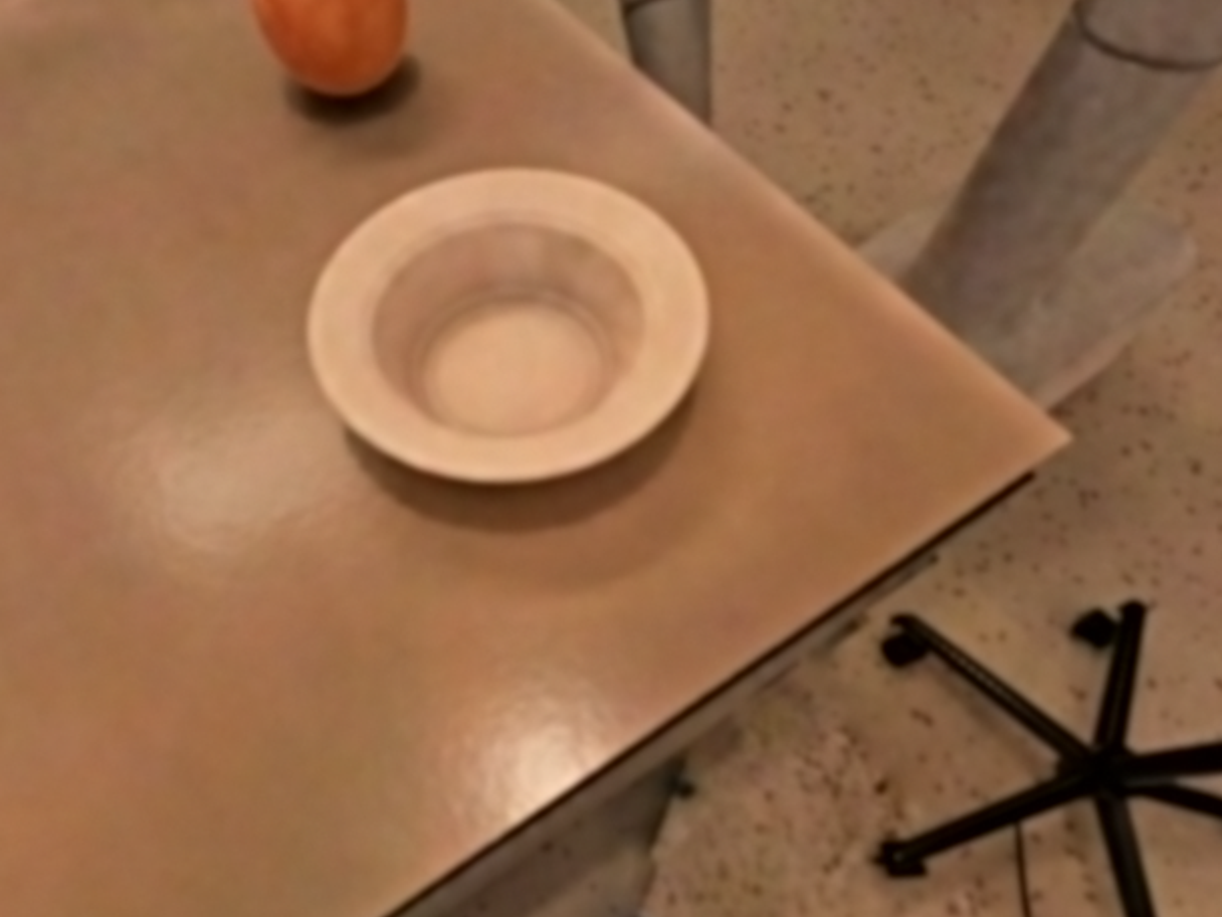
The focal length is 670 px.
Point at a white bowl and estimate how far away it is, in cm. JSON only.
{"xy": [513, 360], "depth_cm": 29.6}
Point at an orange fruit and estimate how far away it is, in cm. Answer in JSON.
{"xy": [326, 3], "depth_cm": 31.6}
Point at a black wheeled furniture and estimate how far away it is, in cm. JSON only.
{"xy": [1078, 765], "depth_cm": 87.7}
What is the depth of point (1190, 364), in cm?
125.9
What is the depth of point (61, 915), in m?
0.217
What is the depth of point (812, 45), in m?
1.684
